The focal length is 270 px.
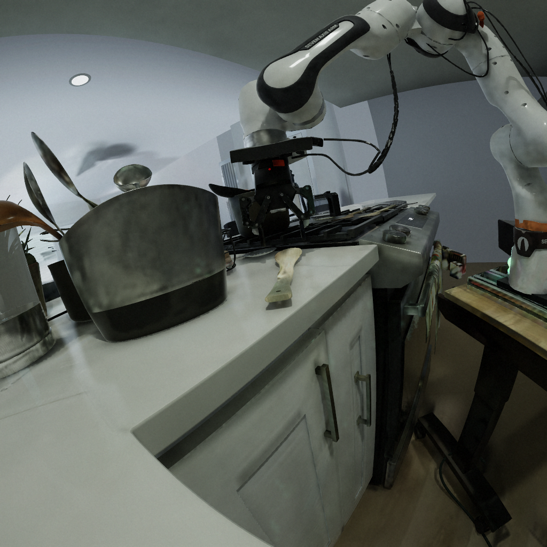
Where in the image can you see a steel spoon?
(44, 150)

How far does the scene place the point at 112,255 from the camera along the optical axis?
246 millimetres

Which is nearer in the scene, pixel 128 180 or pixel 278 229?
pixel 128 180

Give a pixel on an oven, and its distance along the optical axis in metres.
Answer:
(404, 348), 0.550 metres

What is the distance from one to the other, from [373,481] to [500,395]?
57.6 centimetres

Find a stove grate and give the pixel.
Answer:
(352, 232)

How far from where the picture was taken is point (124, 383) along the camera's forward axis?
18.5cm

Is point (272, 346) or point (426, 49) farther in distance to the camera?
point (426, 49)

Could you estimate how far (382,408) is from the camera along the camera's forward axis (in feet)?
2.054

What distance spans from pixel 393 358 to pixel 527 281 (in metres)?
0.375

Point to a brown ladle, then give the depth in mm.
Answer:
(14, 212), 176 mm

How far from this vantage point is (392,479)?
0.677 metres

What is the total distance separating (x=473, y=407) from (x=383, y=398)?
0.992 ft

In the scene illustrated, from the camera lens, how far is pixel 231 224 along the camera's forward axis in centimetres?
184.1

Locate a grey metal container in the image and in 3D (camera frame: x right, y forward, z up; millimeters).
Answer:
(134,283), at (-148, 261, -11)

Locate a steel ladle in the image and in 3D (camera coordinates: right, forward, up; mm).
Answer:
(130, 179), at (-248, 401, 163)

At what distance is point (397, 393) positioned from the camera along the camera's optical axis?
584mm

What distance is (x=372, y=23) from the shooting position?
1.064ft

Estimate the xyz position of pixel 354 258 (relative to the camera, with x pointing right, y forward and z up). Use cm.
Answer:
(13.5, 43.4, 2.5)

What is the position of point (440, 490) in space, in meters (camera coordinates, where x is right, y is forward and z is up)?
(0.611, 0.618, -0.790)

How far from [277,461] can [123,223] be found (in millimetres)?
325

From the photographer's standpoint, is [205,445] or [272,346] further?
[272,346]

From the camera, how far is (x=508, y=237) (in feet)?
2.161
